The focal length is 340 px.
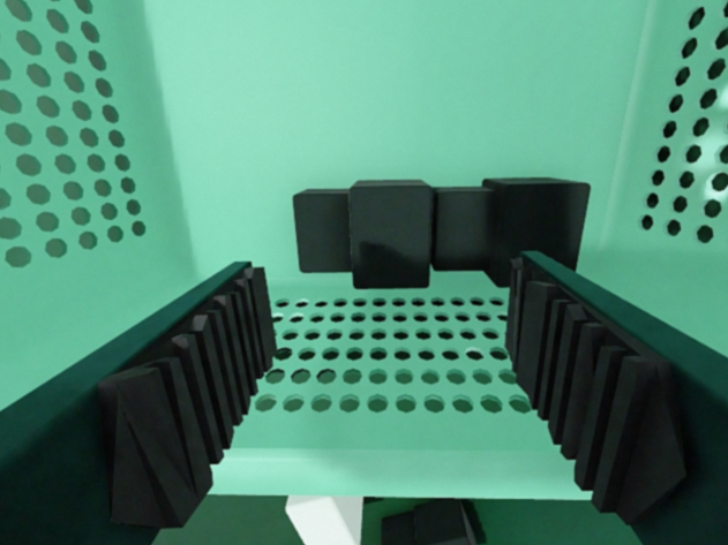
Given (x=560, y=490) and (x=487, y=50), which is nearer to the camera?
(x=560, y=490)

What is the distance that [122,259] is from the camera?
0.165 metres

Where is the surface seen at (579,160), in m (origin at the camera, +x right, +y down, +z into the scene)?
(0.109, -0.056, 0.166)

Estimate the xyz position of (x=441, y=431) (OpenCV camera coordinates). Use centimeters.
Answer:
(2.6, 5.3, 11.2)

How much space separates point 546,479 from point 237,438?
0.099 meters

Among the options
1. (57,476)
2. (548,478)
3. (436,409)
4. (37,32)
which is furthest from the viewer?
(436,409)

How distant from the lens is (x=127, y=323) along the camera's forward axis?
158 mm

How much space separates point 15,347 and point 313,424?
0.108 m

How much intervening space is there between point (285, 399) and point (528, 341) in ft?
0.309

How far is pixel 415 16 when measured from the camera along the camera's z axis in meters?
0.151

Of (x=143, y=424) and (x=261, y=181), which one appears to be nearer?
(x=143, y=424)

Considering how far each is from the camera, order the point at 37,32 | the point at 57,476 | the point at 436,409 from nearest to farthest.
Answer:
the point at 57,476 < the point at 37,32 < the point at 436,409

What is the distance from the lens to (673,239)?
0.144 m

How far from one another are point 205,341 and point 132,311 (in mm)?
137

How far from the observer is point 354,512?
21.8 cm

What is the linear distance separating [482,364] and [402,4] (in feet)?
0.526

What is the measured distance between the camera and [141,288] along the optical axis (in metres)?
0.171

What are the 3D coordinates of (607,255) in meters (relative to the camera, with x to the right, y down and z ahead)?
(0.131, -0.009, 0.177)

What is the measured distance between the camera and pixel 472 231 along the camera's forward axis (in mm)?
155

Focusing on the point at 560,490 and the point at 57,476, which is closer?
the point at 57,476

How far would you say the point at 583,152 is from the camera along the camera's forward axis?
0.165 m

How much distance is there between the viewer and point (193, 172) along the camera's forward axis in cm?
18.0

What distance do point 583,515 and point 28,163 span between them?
0.420 m
